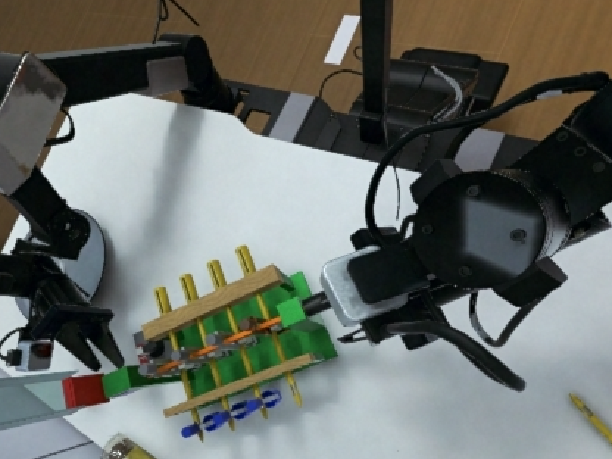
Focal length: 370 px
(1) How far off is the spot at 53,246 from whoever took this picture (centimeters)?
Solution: Approximately 46.1 cm
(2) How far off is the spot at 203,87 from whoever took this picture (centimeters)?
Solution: Approximately 67.9 cm
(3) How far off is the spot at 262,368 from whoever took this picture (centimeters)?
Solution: Approximately 49.5 cm
